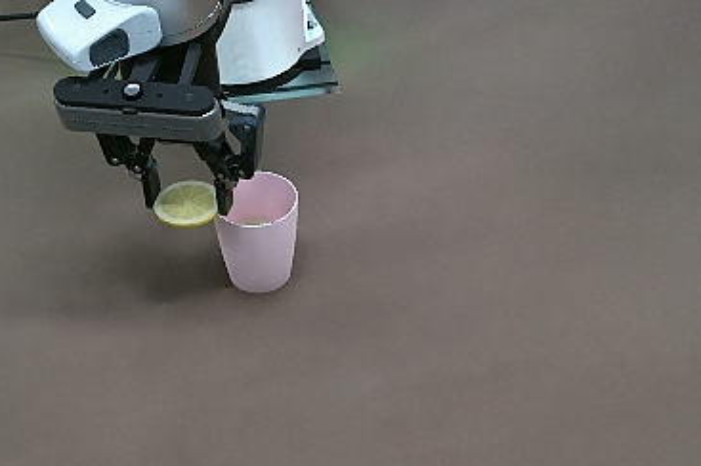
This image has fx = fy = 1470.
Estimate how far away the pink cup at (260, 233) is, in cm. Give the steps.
Actual span ≈ 6.6 cm
Opposite edges: (218, 233), (295, 233)
Span in the image = 295 - 218 = 77 px
Depth = focal length * actual span / span in the image = 1470 * 6.6 / 77 = 126.0 cm
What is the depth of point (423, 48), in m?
1.558
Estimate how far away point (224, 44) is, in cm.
147.4
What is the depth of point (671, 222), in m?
1.351
